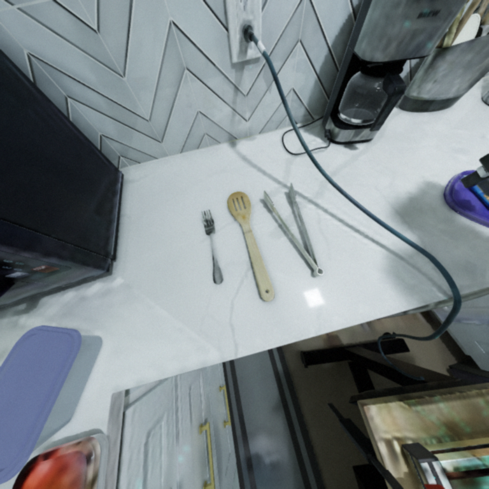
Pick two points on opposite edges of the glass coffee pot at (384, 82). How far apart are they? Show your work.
True size ≈ 14.2 cm
Opposite edges: (350, 78), (394, 108)
Apparent size = √((394 - 350)² + (108 - 78)²) = 53 px
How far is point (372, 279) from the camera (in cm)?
28.4
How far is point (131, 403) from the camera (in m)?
0.31
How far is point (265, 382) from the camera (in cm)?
91.9
